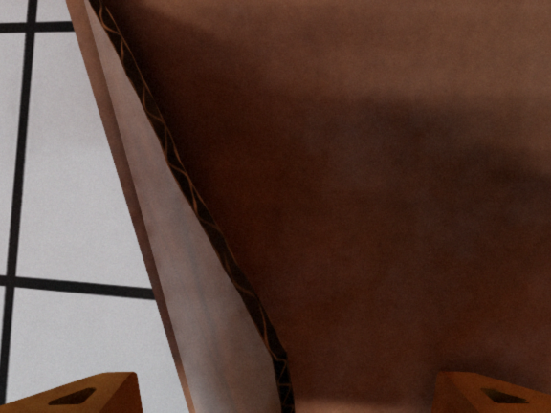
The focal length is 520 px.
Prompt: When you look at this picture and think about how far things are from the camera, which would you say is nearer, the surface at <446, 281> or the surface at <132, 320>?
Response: surface at <446, 281>

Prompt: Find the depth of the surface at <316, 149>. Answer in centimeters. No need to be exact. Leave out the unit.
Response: 8

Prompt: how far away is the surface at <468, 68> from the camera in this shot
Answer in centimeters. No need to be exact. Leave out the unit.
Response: 7

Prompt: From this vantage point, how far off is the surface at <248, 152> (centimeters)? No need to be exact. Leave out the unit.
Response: 8

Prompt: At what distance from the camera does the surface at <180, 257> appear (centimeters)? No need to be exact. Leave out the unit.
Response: 7

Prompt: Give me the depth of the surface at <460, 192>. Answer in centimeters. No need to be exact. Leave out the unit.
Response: 8

